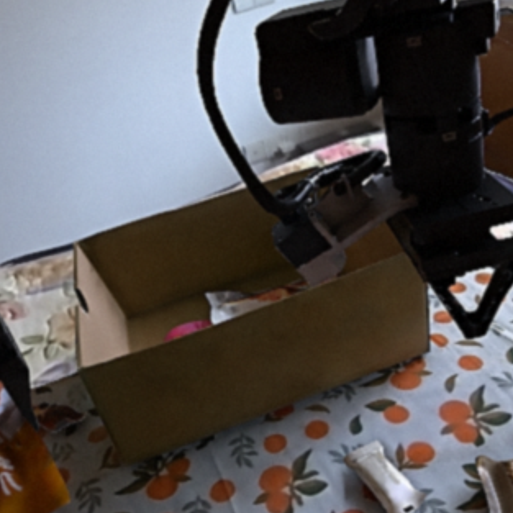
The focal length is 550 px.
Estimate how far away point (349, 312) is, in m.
0.496
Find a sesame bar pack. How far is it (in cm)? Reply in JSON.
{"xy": [507, 482], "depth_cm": 39.9}
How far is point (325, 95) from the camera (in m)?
0.341
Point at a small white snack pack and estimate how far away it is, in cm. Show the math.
Location: (400, 499)
Opposite edges: (360, 447), (411, 511)
Apparent size = sqrt((411 - 360)^2 + (511 - 447)^2) = 82 px
Real size: about 6.5 cm
Depth = focal length * real size / apparent size = 550 * 6.5 / 82 = 43.6 cm
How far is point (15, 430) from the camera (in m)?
0.416
